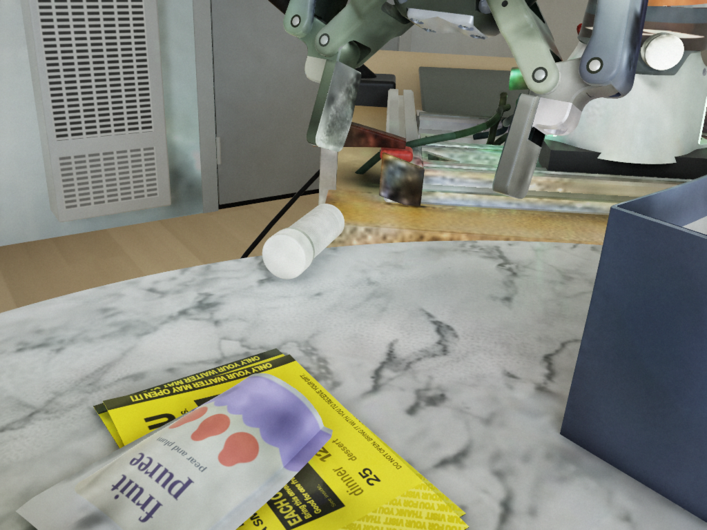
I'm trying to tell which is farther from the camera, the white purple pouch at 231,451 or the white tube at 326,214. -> white tube
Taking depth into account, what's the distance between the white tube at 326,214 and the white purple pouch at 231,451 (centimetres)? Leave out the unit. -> 27.1
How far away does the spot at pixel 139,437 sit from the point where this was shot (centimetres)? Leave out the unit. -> 32.0
